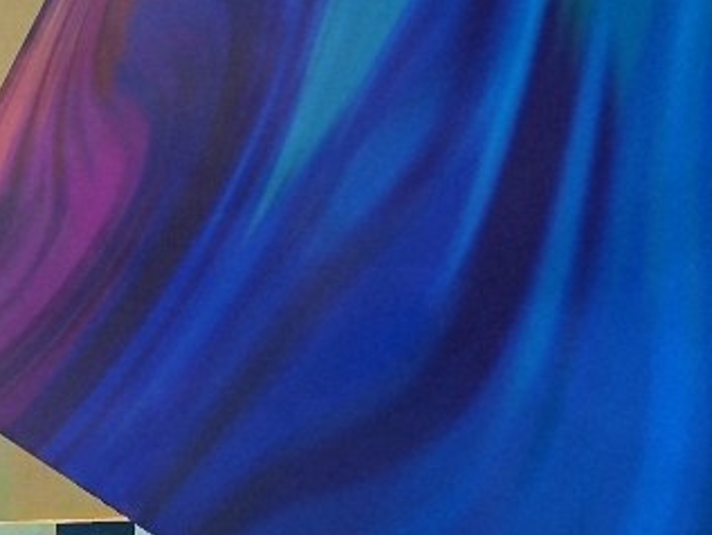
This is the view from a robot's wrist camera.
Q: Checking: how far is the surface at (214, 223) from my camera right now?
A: 149 millimeters
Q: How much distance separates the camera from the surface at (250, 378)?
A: 128 millimeters
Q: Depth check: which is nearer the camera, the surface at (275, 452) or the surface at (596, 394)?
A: The surface at (596, 394)
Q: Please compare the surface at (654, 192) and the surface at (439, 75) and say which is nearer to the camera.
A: The surface at (654, 192)
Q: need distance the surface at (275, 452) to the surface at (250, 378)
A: 11 millimeters
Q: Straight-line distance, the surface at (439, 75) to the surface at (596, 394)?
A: 44 millimeters
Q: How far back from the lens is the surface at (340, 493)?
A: 109 millimeters
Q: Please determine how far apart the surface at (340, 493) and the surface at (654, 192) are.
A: 36 millimeters
